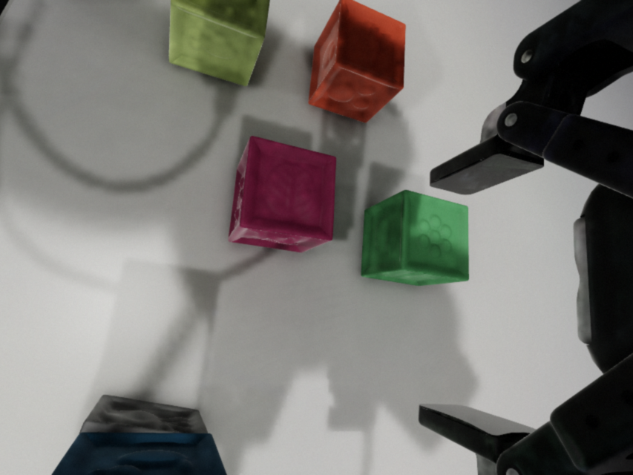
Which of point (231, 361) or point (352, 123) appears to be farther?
point (352, 123)

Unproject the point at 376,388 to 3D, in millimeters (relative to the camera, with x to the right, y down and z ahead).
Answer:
(43, 109, 265)

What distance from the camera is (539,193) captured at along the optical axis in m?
0.38

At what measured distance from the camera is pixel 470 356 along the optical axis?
30.3 cm

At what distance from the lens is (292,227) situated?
8.04 inches

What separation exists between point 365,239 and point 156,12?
217 millimetres

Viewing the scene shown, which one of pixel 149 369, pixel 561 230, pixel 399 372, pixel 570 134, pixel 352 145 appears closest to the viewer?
pixel 570 134

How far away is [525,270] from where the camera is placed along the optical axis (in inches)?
13.63

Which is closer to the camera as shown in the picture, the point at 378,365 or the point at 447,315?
the point at 378,365

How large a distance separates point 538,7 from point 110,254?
0.53m

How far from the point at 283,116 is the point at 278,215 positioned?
0.347 feet

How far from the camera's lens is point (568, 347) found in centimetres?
35.0

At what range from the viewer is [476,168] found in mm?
131

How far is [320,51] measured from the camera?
0.946 ft

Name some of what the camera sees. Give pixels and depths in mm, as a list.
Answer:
- magenta cube (270, 192): 206 mm
- green cube (421, 257): 238 mm
- grey cube (130, 414): 178 mm
- orange cube (357, 49): 248 mm

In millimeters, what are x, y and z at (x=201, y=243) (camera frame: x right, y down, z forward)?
(-74, 4, 235)

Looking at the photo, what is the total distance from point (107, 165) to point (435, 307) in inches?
10.12

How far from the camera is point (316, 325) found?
25.5cm
